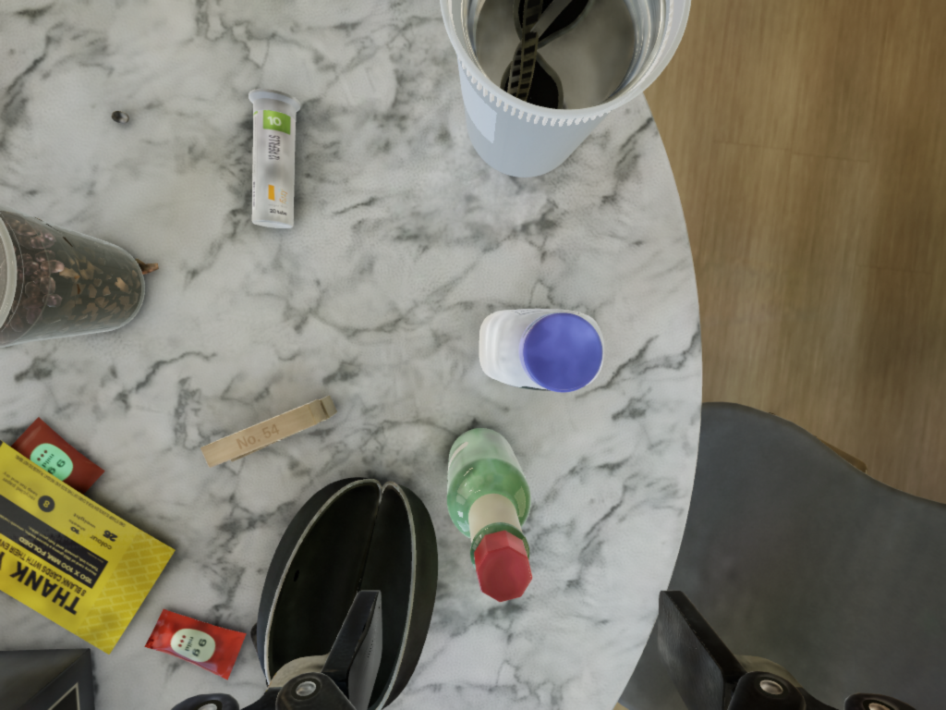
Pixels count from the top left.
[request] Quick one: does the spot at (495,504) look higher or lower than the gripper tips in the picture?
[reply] higher
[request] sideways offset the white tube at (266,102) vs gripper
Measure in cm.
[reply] 15.2 centimetres to the left
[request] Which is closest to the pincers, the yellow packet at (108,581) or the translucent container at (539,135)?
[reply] the translucent container
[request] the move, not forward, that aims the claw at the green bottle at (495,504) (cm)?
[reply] 0.3 centimetres to the left, then 0.3 centimetres up
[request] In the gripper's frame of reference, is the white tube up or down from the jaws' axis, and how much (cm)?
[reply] 23.9 centimetres up
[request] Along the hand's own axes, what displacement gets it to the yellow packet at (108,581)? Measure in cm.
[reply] 28.5 centimetres to the left, then 9.9 centimetres down, then 19.1 centimetres forward
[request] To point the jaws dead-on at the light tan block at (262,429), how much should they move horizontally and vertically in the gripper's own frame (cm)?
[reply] 15.1 centimetres to the left, then 2.3 centimetres up
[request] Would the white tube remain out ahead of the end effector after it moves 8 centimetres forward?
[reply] yes
